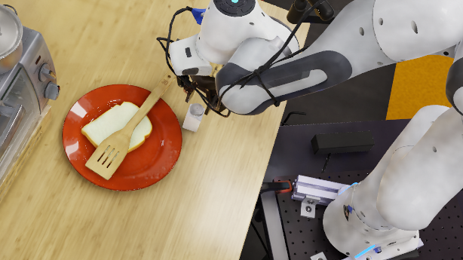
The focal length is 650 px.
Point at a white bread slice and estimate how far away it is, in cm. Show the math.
Pixel: (110, 117)
Endpoints: (88, 138), (134, 104)
Span in the image = sqrt((134 - 88)^2 + (138 - 104)^2) = 57 px
Real span: about 13.0 cm
Depth = focal length * real span / span in the image = 650 * 13.0 / 57 = 148.2 cm
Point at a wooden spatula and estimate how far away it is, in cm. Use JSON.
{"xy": [118, 138], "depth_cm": 139.9}
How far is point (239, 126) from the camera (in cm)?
149.8
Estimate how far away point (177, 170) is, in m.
1.423
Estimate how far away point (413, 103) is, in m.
2.630
